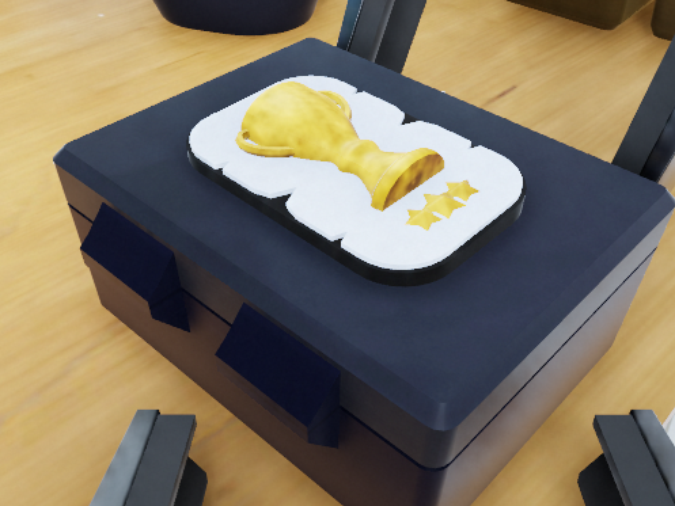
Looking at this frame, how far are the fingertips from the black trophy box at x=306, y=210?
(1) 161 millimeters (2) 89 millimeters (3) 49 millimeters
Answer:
3
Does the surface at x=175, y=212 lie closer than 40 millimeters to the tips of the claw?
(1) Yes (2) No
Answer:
2
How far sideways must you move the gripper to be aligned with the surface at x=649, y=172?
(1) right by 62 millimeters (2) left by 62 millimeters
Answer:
1
